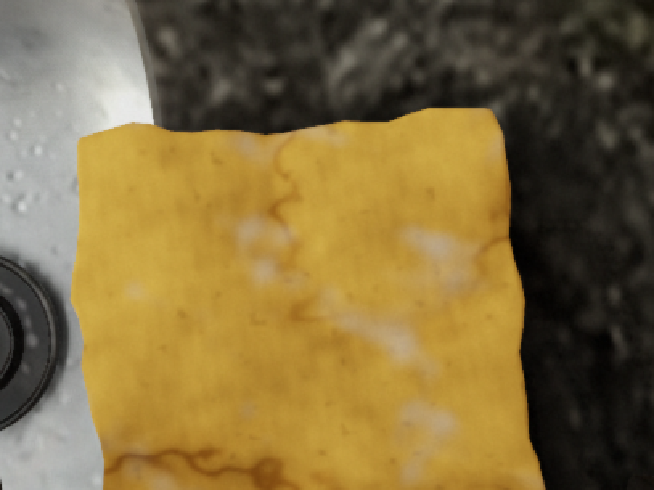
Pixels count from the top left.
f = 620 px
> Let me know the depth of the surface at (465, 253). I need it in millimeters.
Approx. 101 mm.
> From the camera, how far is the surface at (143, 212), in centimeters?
Approx. 10.1 cm.
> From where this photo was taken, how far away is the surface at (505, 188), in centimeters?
Approx. 10.2 cm.
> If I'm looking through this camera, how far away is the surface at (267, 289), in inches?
Approx. 4.0 in.
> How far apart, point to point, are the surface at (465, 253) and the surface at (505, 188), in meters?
Approx. 0.013 m.
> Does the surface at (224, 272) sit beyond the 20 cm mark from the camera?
No.
